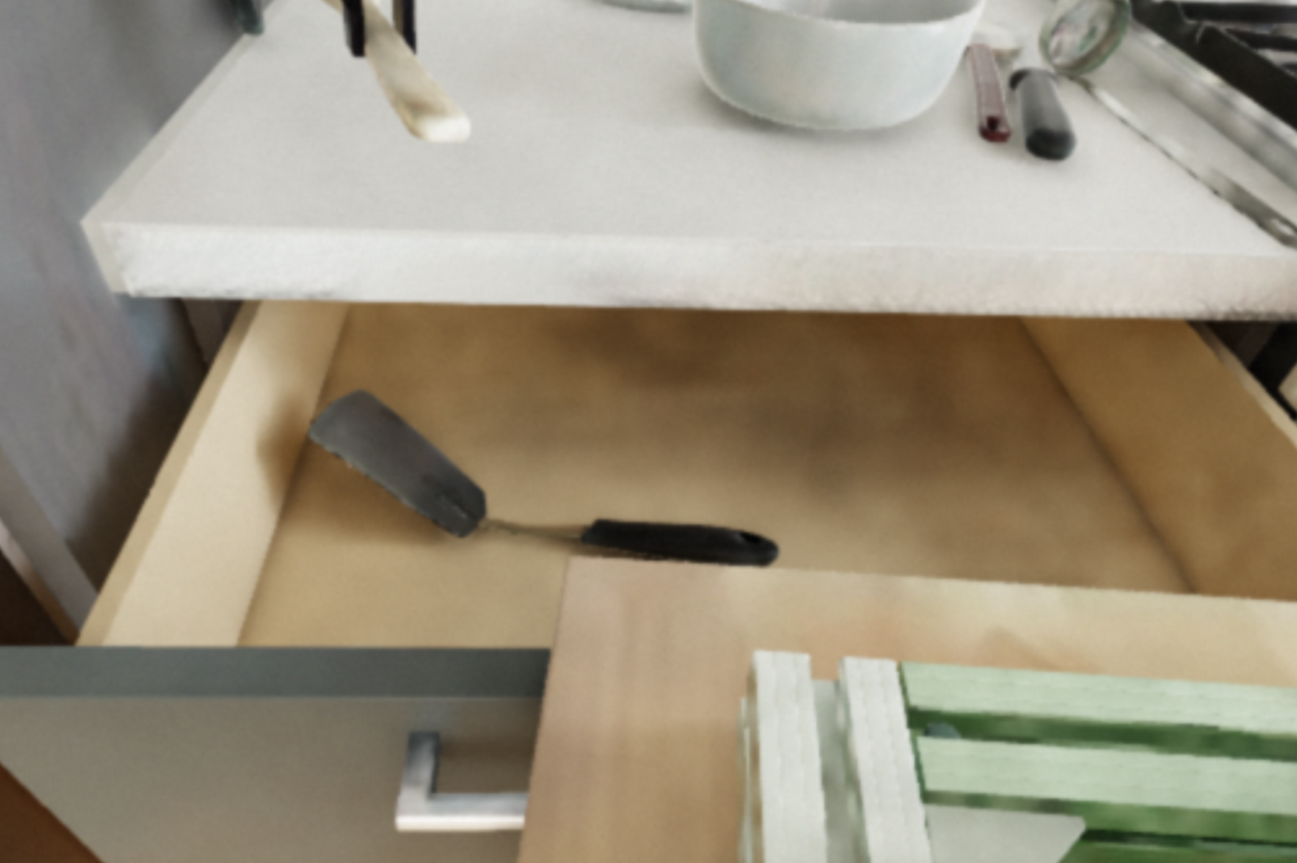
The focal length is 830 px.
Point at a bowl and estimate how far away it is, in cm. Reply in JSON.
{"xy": [830, 14], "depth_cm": 59.7}
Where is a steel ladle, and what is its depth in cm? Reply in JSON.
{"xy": [1086, 14], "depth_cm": 59.9}
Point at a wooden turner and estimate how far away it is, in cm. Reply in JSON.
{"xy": [399, 65], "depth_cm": 39.1}
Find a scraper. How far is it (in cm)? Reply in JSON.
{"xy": [985, 68], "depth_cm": 58.9}
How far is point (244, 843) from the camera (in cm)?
38.4
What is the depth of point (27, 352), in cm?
36.4
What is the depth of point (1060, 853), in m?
0.193
